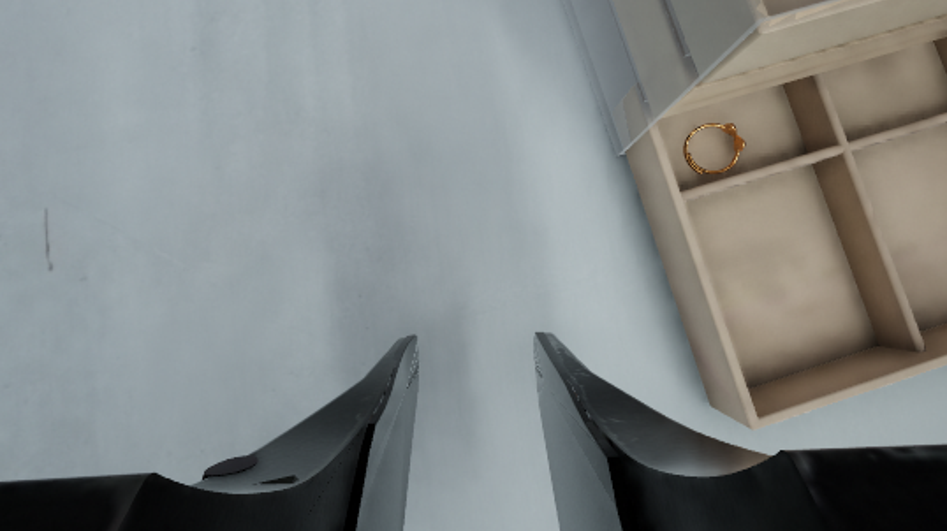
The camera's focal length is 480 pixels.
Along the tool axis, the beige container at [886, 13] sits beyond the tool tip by forty-four millimetres.
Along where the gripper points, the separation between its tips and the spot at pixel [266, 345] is thirty-one millimetres.
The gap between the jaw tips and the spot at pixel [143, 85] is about one hundred eighty-four millimetres.
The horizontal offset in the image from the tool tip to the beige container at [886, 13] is one hundred nine millimetres to the right.
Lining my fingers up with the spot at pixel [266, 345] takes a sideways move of eighty-four millimetres to the left.
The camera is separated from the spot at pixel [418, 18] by two hundred fifteen millimetres.
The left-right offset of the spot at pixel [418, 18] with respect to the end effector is twenty-one millimetres to the left.
